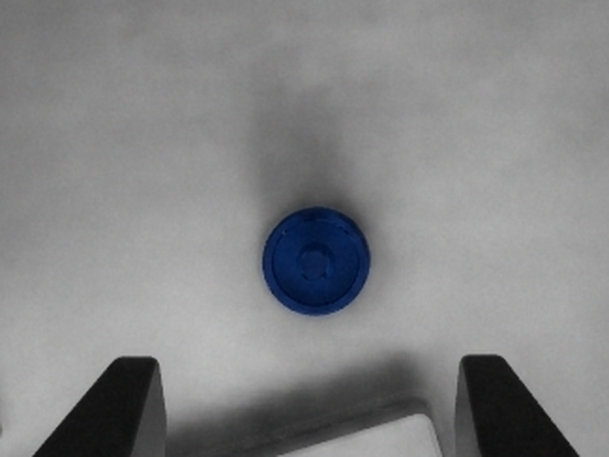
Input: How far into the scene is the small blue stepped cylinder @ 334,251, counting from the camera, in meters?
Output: 0.134m.
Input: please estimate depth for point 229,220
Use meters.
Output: 0.148m.
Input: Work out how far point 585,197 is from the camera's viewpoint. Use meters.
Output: 0.147m.
